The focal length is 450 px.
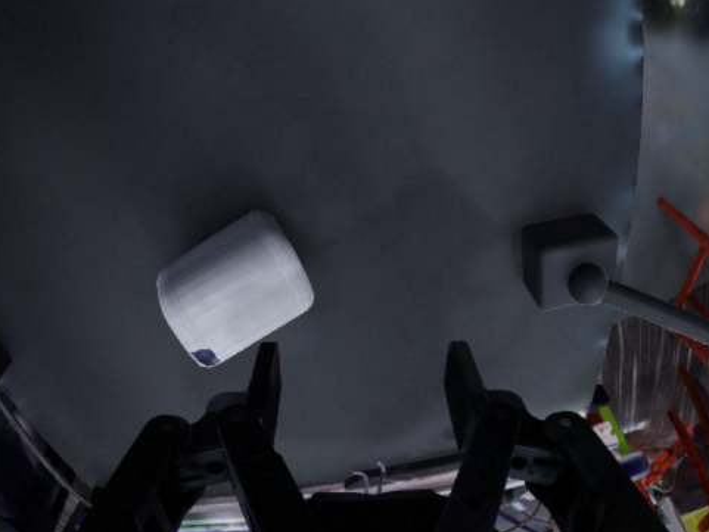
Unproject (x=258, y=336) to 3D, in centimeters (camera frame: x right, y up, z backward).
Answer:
(-5.4, -3.9, -24.6)

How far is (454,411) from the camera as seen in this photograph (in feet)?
0.477

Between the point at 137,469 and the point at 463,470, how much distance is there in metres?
0.080

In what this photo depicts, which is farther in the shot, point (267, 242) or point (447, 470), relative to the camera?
point (447, 470)

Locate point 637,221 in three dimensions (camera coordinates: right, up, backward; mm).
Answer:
(840, 147, -1156)

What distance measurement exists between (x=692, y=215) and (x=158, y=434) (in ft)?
5.071

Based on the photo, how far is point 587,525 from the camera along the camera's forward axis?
0.322 ft

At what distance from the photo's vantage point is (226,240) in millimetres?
254

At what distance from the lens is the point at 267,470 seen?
94 mm

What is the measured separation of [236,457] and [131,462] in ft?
0.092

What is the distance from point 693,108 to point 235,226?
133.3cm

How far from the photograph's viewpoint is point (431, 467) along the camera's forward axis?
41.2 cm

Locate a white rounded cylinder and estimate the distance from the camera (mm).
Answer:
(227, 279), 228 mm

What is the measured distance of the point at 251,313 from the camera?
0.771ft

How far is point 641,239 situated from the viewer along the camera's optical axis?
1.186 metres

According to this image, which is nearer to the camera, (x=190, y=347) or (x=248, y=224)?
(x=190, y=347)

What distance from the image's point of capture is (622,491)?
0.087 meters

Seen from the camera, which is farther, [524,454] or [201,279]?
[201,279]
